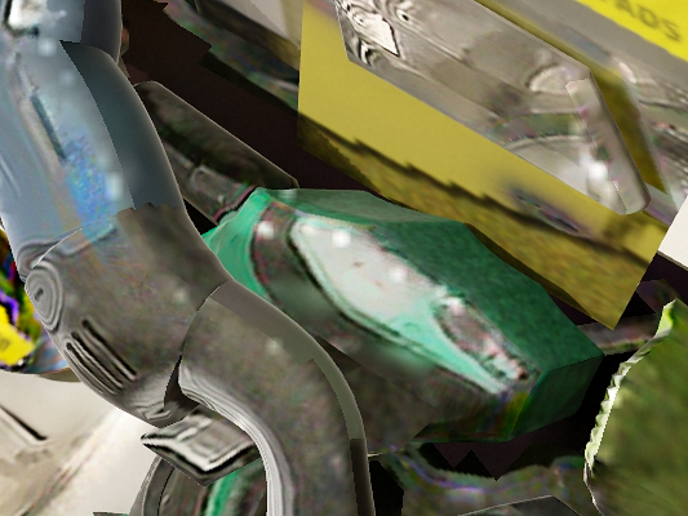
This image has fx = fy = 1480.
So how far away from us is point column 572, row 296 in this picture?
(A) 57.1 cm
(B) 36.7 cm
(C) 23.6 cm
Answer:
(A) 57.1 cm
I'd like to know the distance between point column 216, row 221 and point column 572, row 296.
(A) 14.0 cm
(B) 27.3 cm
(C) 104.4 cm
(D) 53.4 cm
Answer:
(A) 14.0 cm
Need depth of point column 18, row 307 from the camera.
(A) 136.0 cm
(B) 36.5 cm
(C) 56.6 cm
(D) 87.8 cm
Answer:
(C) 56.6 cm
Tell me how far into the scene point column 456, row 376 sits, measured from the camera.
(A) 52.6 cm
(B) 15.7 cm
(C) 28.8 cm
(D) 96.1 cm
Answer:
(A) 52.6 cm
